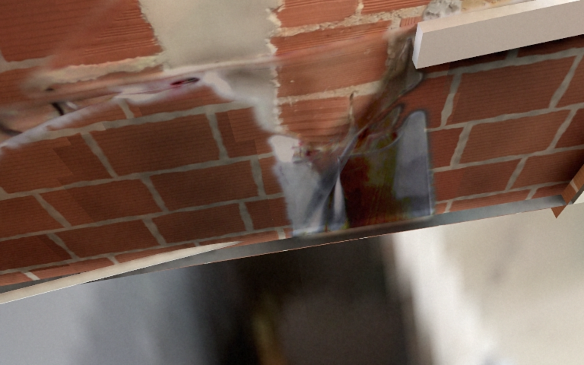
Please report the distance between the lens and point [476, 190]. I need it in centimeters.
163 cm
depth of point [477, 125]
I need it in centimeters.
132 cm
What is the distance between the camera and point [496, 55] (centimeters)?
111 cm
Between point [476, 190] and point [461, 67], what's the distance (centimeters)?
64 cm
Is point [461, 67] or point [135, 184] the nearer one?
Point [461, 67]
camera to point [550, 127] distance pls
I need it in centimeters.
138 cm
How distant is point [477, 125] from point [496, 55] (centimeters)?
26 cm
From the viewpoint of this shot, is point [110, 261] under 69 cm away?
No
